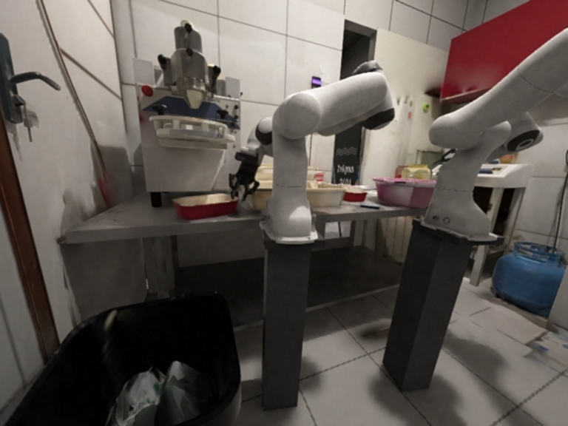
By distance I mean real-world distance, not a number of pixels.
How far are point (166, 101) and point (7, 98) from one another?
423 millimetres

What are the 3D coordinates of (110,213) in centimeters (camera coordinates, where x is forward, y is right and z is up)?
(80.7, -67.0, -0.1)

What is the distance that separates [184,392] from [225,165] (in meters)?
0.810

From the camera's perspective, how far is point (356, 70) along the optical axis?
0.690 m

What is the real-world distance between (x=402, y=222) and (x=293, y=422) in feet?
6.341

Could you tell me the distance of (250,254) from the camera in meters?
1.791

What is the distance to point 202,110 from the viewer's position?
86.6 centimetres

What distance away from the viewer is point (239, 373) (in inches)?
19.34

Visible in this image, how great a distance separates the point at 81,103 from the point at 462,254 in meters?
1.528

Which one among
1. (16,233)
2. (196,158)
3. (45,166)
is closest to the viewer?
(16,233)

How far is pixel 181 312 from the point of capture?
0.734 m

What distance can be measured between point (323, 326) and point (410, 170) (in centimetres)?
120.8

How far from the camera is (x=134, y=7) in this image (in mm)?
1178

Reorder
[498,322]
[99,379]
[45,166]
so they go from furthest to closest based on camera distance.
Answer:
[498,322], [99,379], [45,166]

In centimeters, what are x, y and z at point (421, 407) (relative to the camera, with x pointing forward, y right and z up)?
(87.2, 57.7, -81.2)

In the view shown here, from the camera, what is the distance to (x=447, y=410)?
33.94 inches

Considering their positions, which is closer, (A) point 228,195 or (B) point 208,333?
(B) point 208,333

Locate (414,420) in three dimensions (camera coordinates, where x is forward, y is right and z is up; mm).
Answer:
(825, 516, -820)

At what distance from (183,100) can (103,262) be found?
76.7 cm

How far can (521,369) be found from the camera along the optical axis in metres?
1.055

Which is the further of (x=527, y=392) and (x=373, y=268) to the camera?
(x=373, y=268)

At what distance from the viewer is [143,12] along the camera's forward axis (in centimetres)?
119.5
